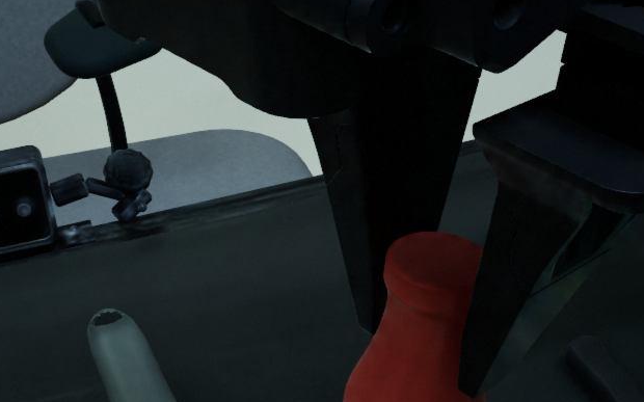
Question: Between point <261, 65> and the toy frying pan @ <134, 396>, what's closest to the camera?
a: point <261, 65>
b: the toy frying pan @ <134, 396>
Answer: a: point <261, 65>

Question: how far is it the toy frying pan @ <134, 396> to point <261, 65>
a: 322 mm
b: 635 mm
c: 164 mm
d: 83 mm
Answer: a: 322 mm

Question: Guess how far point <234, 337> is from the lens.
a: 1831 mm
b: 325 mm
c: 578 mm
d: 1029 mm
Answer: c: 578 mm

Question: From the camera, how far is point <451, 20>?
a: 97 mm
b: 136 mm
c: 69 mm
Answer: b: 136 mm

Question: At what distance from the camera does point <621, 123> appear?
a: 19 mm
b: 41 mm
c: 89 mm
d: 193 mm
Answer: d: 193 mm

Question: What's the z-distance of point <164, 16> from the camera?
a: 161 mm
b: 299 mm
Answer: a: 161 mm

